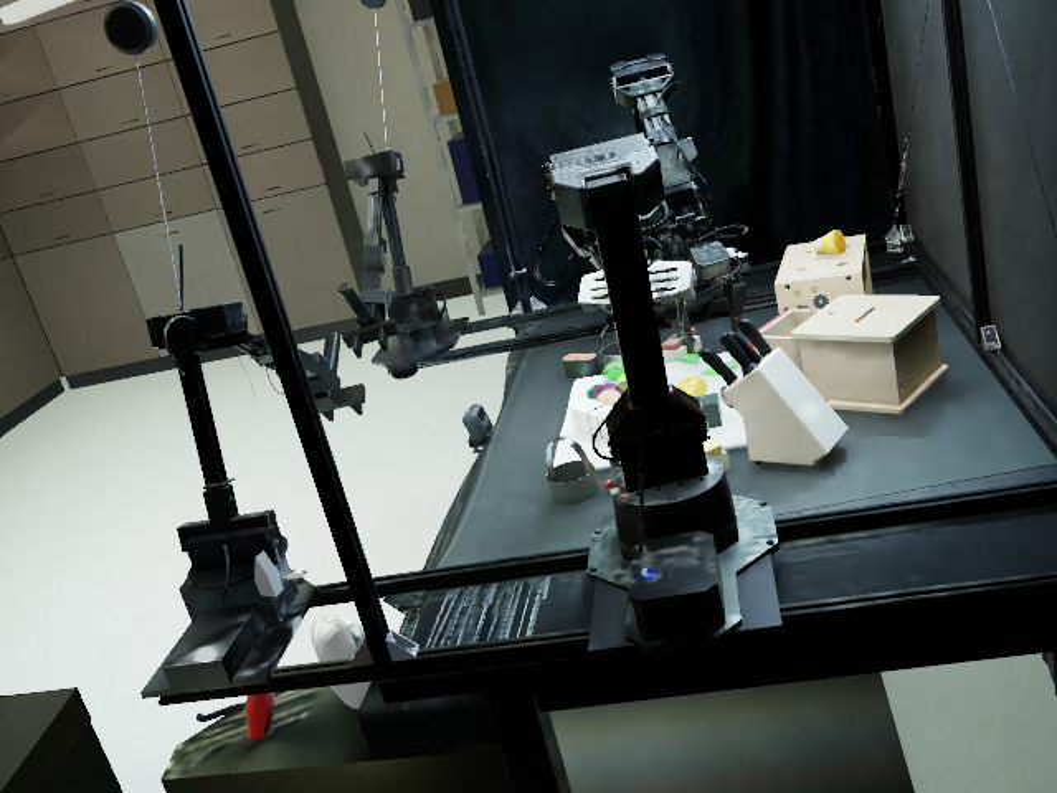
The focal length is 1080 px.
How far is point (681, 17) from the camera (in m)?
2.01
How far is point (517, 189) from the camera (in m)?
2.16
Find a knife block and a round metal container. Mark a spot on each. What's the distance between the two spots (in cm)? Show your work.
Knife block: at (773, 415), depth ≈ 133.7 cm
Round metal container: at (577, 478), depth ≈ 146.3 cm
Difference in the image plane ≈ 25.2 cm
Depth difference = 146.3 - 133.7 = 12.6 cm
Straight-line distance = sqrt(difference in the image plane^2 + depth difference^2) = sqrt(25.2^2 + 12.6^2) = 28.2 cm
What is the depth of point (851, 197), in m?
2.08
